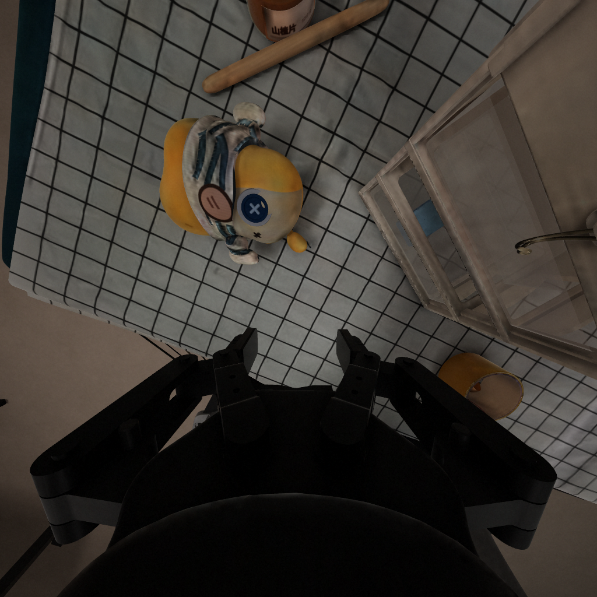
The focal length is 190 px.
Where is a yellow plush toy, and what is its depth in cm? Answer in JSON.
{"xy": [227, 162], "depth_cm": 18.2}
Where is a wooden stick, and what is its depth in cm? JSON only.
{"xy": [316, 32], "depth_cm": 22.7}
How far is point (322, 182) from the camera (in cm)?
27.6
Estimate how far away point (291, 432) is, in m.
0.061
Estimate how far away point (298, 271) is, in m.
0.305
